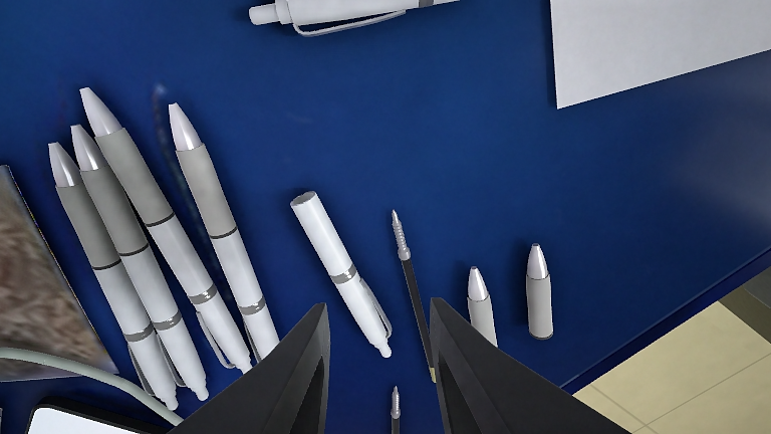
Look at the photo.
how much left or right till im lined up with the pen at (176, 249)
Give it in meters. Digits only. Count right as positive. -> -0.083
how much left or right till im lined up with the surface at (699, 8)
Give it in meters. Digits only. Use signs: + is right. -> 0.113
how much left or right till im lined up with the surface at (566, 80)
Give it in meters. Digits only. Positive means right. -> 0.072
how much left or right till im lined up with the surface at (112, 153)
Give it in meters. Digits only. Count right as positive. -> -0.095
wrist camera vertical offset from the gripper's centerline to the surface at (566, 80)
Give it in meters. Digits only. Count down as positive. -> -0.058
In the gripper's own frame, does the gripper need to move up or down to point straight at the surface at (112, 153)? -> up
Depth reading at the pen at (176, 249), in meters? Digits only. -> 0.158
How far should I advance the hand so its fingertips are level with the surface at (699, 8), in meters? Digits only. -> 0.060
